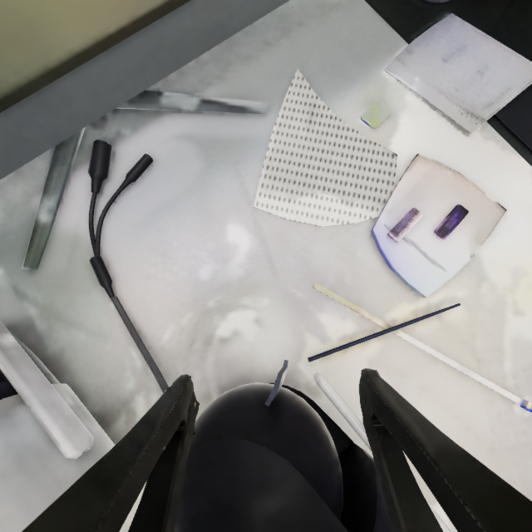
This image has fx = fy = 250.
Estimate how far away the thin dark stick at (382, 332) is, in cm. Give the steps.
Physical size ≈ 14.8 cm
Edge pixels: (308, 360), (460, 304)
Size in pixels = √((460 − 308)² + (360 − 304)²) = 162 px
Depth = focal length × physical size / size in pixels = 250 × 14.8 / 162 = 22.8 cm
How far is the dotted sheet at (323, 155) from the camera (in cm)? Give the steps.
Physical size ≈ 13.8 cm
Edge pixels: (271, 136), (394, 182)
Size in pixels = √((394 − 271)² + (182 − 136)²) = 131 px
Depth = focal length × physical size / size in pixels = 250 × 13.8 / 131 = 26.3 cm
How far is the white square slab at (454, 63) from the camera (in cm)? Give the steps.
Physical size ≈ 12.5 cm
Edge pixels: (418, 37), (508, 103)
Size in pixels = √((508 − 418)² + (103 − 37)²) = 112 px
Depth = focal length × physical size / size in pixels = 250 × 12.5 / 112 = 27.9 cm
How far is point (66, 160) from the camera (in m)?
0.26
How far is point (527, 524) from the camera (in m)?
0.04
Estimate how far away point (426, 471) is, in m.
0.06
